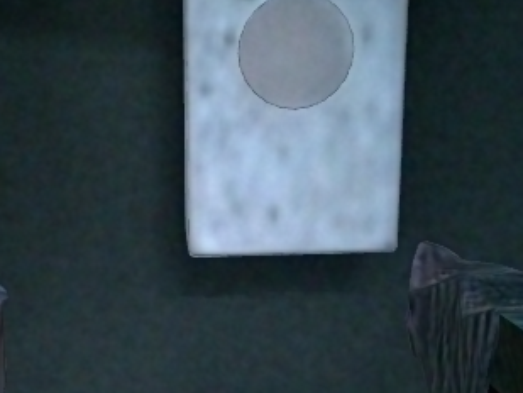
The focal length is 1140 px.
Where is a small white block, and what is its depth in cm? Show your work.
Location: (256, 31)
Edge pixels: (184, 79), (404, 79)
Apparent span = 404 - 184 = 220 px
Physical span ≈ 3.7 cm
Distance = focal length · physical span / apparent span = 1140 · 3.7 / 220 = 19.2 cm
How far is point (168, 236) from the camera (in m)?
0.222
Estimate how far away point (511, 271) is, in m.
0.132
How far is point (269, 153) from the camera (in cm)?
19.6
